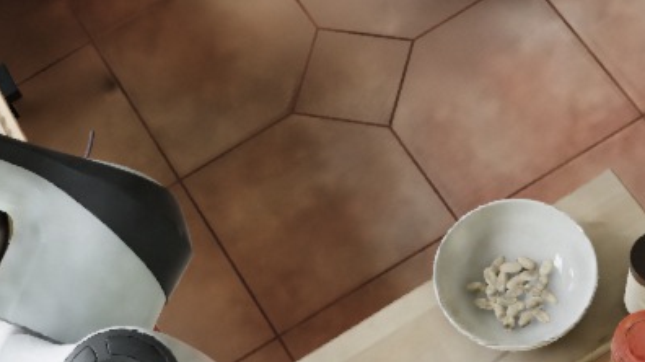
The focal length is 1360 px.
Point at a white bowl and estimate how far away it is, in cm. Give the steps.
Location: (523, 232)
Opposite edges: (433, 274), (597, 274)
Size in pixels = 597 - 433 = 164 px
Actual size ~ 14.4 cm
Depth = focal length * actual size / size in pixels = 1360 * 14.4 / 164 = 119.4 cm
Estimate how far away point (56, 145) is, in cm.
246.7
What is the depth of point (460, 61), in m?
2.38
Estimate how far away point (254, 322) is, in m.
2.27
